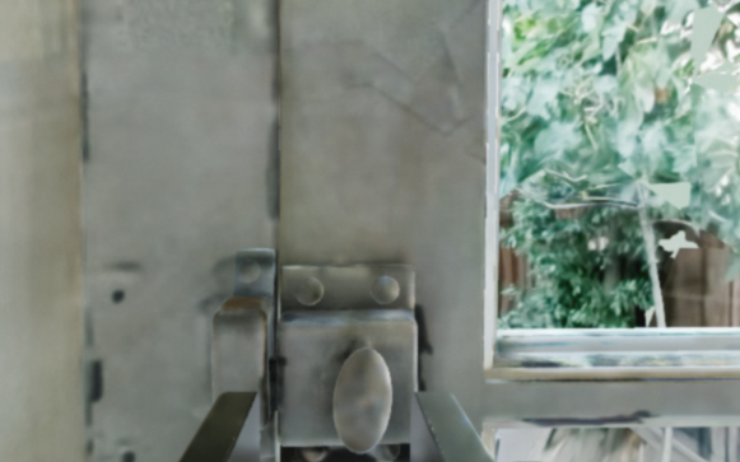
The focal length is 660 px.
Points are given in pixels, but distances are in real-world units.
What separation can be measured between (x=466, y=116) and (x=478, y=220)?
2.4 cm

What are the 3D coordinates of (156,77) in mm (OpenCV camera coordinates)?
(-45, -32, 136)

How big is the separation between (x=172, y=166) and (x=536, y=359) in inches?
3.77

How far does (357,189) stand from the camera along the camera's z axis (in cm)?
14.9

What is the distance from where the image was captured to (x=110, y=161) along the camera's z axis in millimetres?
134

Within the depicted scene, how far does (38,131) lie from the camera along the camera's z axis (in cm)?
11.7

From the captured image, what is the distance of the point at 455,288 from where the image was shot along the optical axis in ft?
0.50

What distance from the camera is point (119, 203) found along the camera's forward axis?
0.14 metres

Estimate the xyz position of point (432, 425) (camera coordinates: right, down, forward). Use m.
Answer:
(0.008, 0.026, 0.091)

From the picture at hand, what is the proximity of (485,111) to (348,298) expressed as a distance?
52 millimetres

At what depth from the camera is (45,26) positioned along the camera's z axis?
118 mm

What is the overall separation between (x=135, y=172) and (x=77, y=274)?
0.079 feet

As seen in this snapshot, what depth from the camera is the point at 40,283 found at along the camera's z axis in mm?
120

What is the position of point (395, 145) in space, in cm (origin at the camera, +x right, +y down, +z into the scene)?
(0.6, -1.9, 14.8)

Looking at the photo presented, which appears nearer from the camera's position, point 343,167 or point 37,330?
point 37,330

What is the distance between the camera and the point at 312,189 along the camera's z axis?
148 millimetres

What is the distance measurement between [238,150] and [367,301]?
0.04m

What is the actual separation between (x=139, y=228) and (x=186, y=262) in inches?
0.49

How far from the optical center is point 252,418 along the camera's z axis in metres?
0.10

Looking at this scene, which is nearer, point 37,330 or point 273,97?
point 37,330
